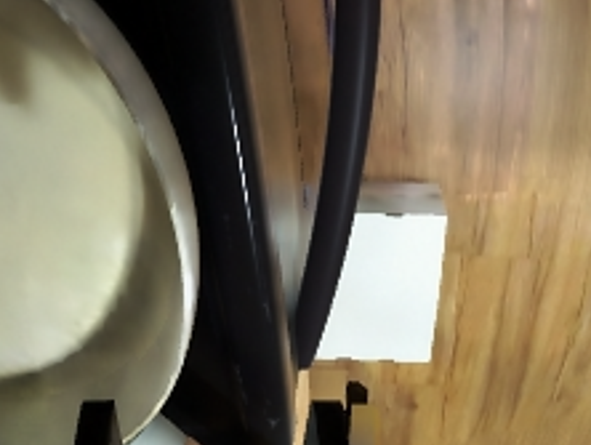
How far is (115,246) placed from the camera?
23.6 cm

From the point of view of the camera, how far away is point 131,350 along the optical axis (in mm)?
260

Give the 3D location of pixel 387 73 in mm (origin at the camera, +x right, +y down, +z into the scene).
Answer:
(184, -296, 1102)

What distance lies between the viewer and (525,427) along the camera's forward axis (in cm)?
155.8

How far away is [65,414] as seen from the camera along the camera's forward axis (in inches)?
10.77

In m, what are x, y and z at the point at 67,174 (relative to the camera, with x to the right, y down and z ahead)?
(-0.091, -0.022, 0.220)

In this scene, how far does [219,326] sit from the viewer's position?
0.911ft

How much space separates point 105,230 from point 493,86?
101.8 centimetres

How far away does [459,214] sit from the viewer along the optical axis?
1.240 metres

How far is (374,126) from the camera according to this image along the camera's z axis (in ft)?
3.812

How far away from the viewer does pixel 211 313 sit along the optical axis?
27.5 centimetres

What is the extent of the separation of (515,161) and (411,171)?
0.226 meters

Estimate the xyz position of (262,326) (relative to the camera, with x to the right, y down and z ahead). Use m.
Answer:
(-0.016, 0.049, 0.266)

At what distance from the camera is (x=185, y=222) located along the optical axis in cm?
17.4
